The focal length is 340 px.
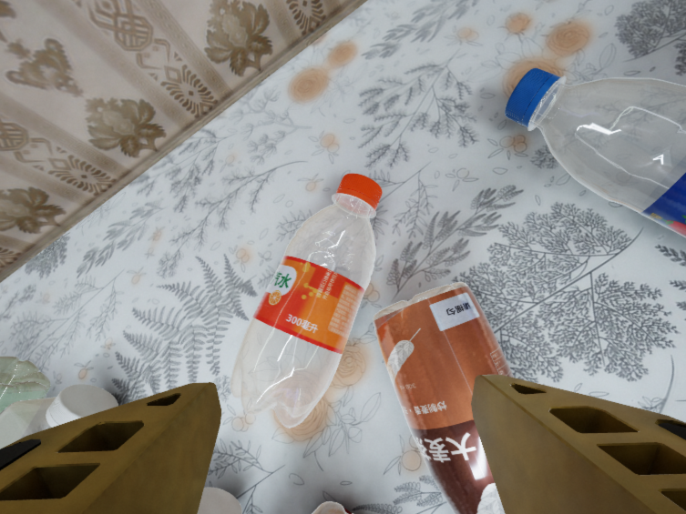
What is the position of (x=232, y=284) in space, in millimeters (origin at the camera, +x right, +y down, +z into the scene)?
(-88, 22, 269)

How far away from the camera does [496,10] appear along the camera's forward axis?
0.27m

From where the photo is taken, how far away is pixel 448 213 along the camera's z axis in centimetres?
23.5

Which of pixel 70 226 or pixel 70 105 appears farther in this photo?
pixel 70 226

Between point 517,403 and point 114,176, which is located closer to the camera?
point 517,403

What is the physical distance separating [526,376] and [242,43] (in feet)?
1.19

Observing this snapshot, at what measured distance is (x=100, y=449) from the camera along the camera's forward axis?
0.07 meters

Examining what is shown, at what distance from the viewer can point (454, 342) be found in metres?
0.15

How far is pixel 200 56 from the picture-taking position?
12.32 inches

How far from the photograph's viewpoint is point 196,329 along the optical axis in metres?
0.27

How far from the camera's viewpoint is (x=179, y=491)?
2.77 inches

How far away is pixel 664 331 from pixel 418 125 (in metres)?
0.20

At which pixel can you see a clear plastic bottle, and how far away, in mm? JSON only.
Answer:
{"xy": [292, 307], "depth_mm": 186}

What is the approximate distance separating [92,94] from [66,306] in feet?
0.63

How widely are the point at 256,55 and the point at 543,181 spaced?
290 millimetres

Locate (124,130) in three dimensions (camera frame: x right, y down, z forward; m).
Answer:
(-0.214, -0.124, 0.330)

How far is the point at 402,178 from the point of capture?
0.827 feet

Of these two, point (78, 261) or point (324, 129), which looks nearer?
point (324, 129)
